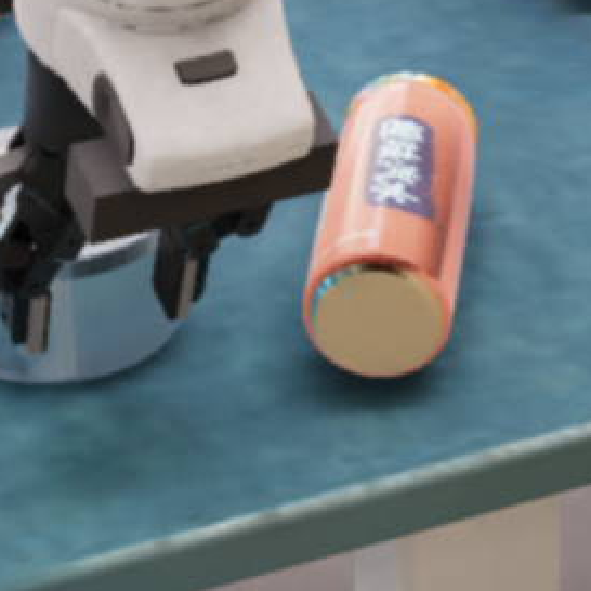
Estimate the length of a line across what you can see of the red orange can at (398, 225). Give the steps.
Real span ≈ 5.8 cm
Endpoints: (320, 211), (465, 237)
Span in pixels = √((465 − 320)² + (237 − 211)²) = 147 px
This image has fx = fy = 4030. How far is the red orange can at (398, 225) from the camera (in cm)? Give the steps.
Depth = focal length × real span ÷ span in pixels = 4030 × 5.8 ÷ 147 = 159.0 cm
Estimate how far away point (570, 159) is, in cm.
170.3
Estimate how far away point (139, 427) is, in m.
1.552
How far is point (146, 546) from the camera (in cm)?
148.8
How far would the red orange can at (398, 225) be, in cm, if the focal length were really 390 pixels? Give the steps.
Depth = focal length × real span ÷ span in pixels = 390 × 5.8 ÷ 147 = 15.4 cm
